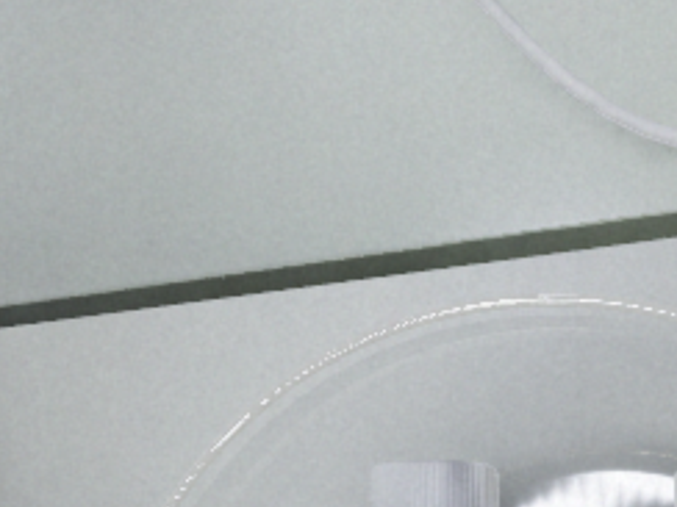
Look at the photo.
Which is farther from the spot the photo was taken from, the surface at (436, 469) or the surface at (120, 350)?
=> The surface at (120, 350)
How far away from the viewer does the surface at (134, 275) sit (inches)?
=> About 10.4 inches
How far apart are the surface at (59, 139) and the surface at (436, 469) in real space, point to point (inches)?
=> About 5.7 inches
What's the z-distance of the surface at (331, 289) from the camera (inches)?
=> About 9.7 inches
How far is the surface at (31, 383) from where the picture was taken (inches)?
=> About 10.5 inches
